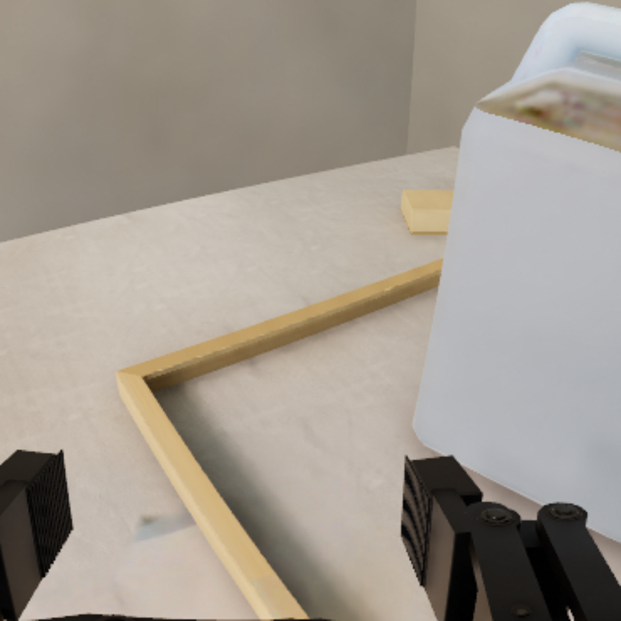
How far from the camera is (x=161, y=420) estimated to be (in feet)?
1.070

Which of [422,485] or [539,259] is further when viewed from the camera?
[539,259]

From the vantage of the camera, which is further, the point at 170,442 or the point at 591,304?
the point at 170,442

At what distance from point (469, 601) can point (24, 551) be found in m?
0.067

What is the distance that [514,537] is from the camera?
0.257 ft

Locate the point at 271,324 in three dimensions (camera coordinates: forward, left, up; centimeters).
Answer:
(40.3, 2.5, -0.9)

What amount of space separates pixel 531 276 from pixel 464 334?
0.050m

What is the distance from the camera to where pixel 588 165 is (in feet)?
0.668

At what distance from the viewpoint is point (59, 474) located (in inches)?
4.07

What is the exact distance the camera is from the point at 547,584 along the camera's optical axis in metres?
0.082

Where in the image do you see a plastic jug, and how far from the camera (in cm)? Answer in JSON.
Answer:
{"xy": [600, 240], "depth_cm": 21.2}

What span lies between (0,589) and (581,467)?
25.6 centimetres

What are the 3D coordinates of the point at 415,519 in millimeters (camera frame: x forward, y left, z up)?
(101, -18, -35)

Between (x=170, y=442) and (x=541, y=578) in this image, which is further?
(x=170, y=442)

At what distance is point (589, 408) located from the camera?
0.810 feet

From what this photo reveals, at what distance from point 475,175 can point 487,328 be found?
0.226 ft

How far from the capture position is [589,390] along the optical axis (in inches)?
9.52

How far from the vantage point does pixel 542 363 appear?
0.254m
